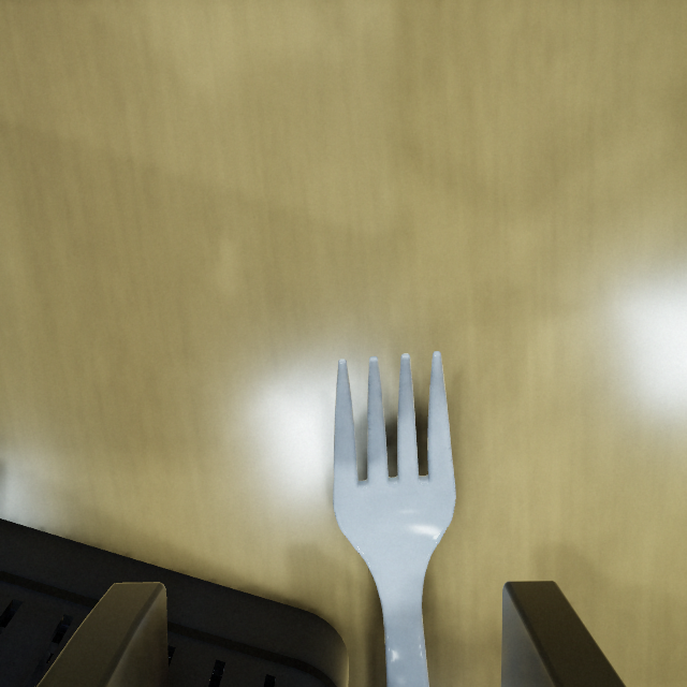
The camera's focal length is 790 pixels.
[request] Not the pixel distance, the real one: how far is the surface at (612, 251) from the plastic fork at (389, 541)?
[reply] 2.9 in
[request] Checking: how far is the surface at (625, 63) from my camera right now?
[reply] 5.5 in
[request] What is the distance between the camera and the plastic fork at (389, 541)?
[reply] 6.5 in
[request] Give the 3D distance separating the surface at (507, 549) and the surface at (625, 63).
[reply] 3.9 in
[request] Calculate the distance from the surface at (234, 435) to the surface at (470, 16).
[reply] 3.6 in
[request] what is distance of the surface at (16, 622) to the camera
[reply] 5.7 in
